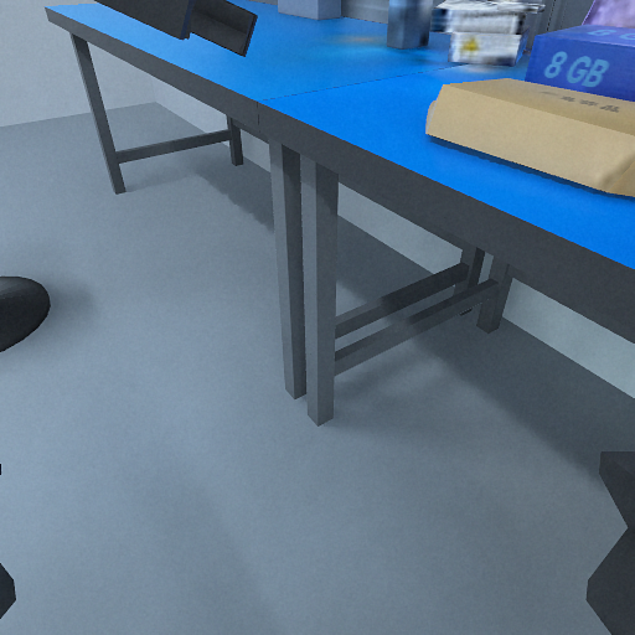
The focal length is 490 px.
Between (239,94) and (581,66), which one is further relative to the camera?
(239,94)

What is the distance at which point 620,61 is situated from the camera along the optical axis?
0.616 meters

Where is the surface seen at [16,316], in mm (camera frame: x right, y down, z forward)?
(-965, -2, 1568)

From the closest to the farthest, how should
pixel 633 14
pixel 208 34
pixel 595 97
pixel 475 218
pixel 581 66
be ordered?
pixel 208 34 → pixel 475 218 → pixel 595 97 → pixel 581 66 → pixel 633 14

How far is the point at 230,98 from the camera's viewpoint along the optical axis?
0.878 metres

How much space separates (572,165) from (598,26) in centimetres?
39.3

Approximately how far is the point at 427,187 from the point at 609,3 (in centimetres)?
51.3

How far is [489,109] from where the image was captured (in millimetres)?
571

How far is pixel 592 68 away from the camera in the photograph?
0.643m

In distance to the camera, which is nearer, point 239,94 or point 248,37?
point 248,37

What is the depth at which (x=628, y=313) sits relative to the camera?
40.9 cm

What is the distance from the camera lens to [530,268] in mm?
474

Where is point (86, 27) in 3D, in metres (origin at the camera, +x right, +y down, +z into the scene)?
(-0.723, -0.906, 1.529)

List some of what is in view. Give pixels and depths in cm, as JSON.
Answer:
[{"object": "brown cardboard box", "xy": [555, 143], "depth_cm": 52.4}, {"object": "white box", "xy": [514, 50], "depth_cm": 97.8}]

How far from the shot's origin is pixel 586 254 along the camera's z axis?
422 mm

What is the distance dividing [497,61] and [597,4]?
0.235 metres

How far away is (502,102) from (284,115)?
1.075 feet

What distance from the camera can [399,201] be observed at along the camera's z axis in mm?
597
